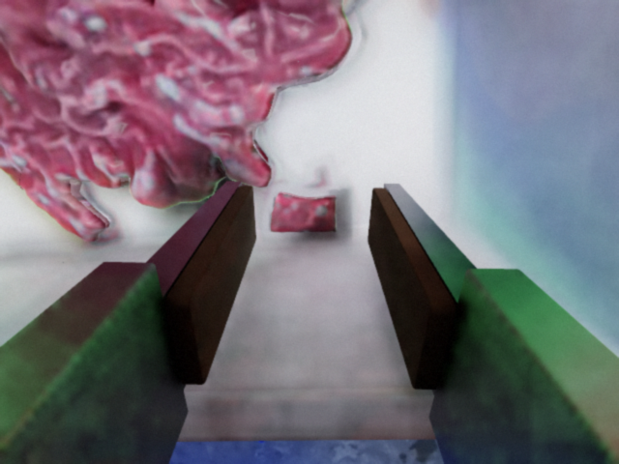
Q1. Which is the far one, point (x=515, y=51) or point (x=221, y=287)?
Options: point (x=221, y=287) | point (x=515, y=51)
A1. point (x=515, y=51)

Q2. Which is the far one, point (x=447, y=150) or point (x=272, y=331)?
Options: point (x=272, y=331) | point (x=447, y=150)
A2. point (x=447, y=150)

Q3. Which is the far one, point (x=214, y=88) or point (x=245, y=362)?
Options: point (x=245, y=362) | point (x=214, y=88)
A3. point (x=214, y=88)

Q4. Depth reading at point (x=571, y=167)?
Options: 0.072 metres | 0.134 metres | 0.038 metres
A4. 0.072 metres

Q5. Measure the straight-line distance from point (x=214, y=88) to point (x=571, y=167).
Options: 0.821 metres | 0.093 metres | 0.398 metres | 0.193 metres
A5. 0.093 metres

